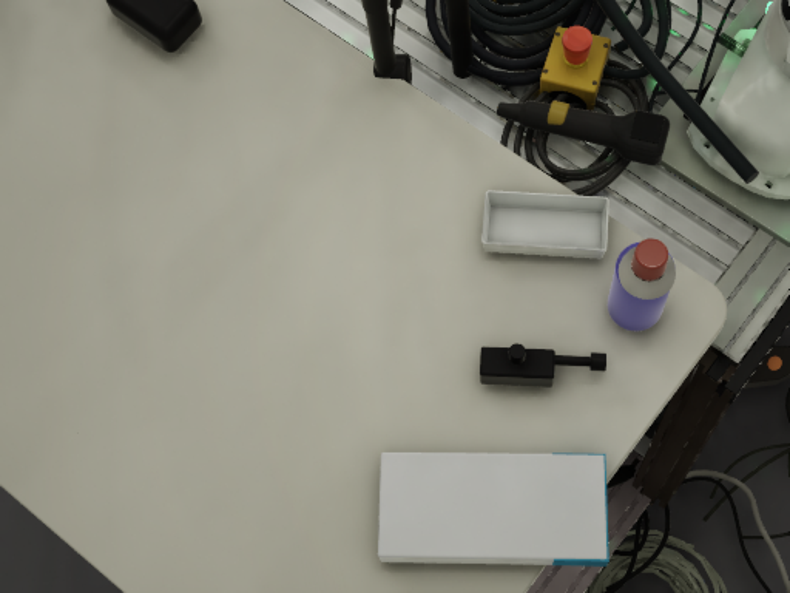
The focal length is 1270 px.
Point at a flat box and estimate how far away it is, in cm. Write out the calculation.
Position in the image: (440, 519)
Edge pixels: (379, 509), (607, 509)
Size in the image = 607 - 379 = 228 px
Real size ≈ 21.3 cm
Depth = focal length · real size / size in the image = 1270 · 21.3 / 228 = 118.6 cm
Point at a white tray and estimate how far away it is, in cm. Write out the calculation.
Position in the image: (520, 218)
Edge pixels: (483, 220), (607, 228)
Size in the image = √((607 - 483)² + (228 - 220)²) = 124 px
Real size ≈ 12.7 cm
Depth = focal length · real size / size in the image = 1270 · 12.7 / 124 = 130.1 cm
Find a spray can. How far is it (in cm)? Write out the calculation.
Position in the image: (645, 277)
Edge pixels: (612, 278), (669, 290)
Size in the image = √((669 - 612)² + (290 - 278)²) = 58 px
Real size ≈ 5.5 cm
Depth = focal length · real size / size in the image = 1270 · 5.5 / 58 = 120.4 cm
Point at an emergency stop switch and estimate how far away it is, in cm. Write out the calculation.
Position in the image: (580, 73)
Edge pixels: (565, 93), (586, 29)
Size in the image = √((586 - 565)² + (93 - 29)²) = 67 px
Real size ≈ 7.7 cm
Depth = focal length · real size / size in the image = 1270 · 7.7 / 67 = 146.0 cm
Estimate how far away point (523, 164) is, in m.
1.351
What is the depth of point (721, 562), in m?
2.013
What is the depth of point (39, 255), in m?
1.357
